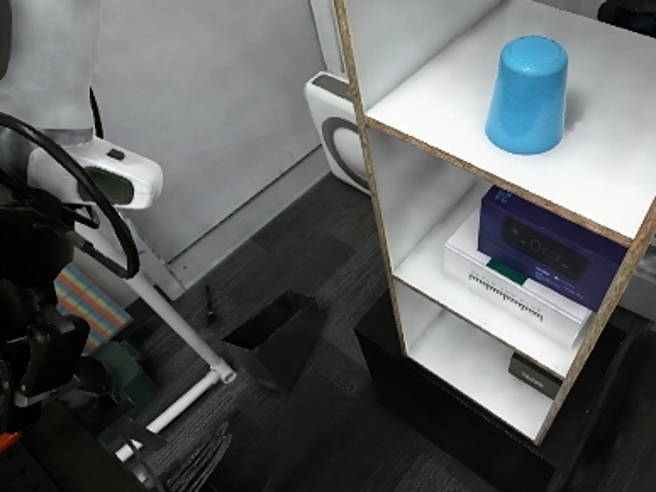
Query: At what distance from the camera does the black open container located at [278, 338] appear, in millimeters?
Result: 1373 mm
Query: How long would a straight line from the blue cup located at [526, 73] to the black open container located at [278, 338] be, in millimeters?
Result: 1110 mm
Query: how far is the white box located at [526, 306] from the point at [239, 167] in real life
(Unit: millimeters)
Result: 1442 mm
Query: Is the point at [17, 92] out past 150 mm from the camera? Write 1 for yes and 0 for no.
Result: 1
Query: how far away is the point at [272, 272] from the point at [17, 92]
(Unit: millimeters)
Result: 1475 mm
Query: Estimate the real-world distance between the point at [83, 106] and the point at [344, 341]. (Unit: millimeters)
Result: 1288 mm
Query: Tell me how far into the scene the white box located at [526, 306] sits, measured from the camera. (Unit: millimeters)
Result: 610 mm
